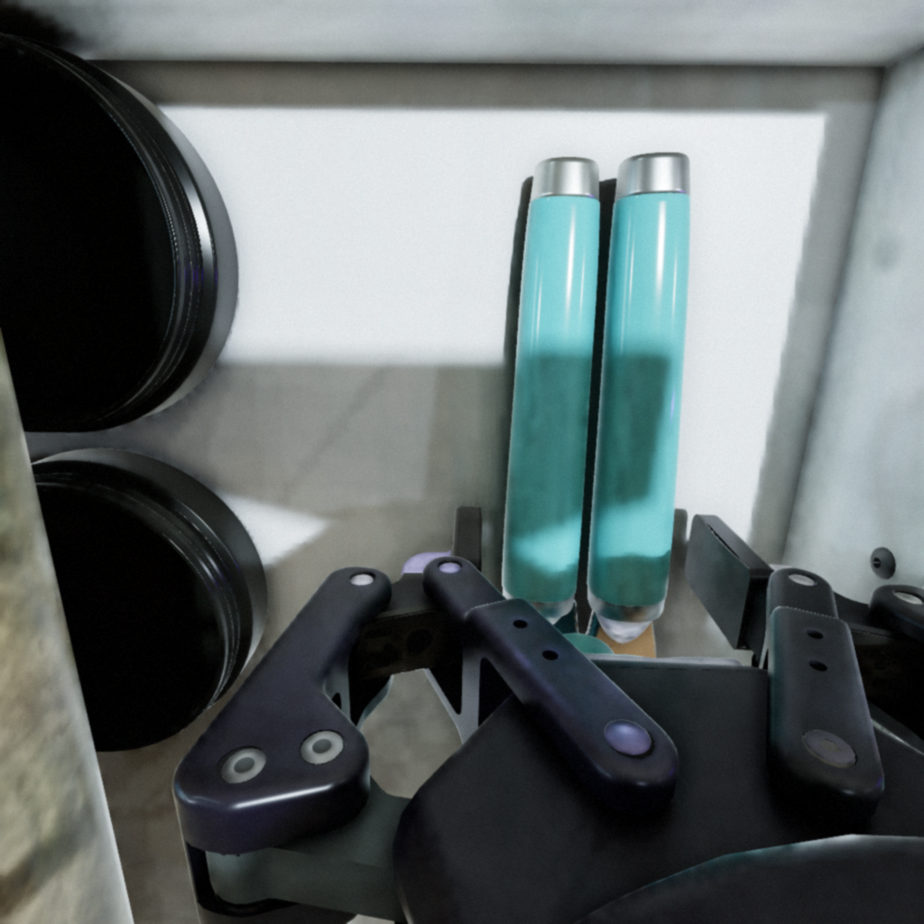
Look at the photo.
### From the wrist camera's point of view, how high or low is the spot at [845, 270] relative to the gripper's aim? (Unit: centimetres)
7.8 cm up.

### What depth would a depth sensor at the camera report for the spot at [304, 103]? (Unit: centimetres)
14.5 cm.

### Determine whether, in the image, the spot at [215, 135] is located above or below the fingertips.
Above.

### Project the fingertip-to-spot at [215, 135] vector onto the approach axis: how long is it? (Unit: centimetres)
0.6 cm.

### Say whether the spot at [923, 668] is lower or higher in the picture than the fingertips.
Lower.

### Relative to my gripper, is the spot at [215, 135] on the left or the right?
Left.

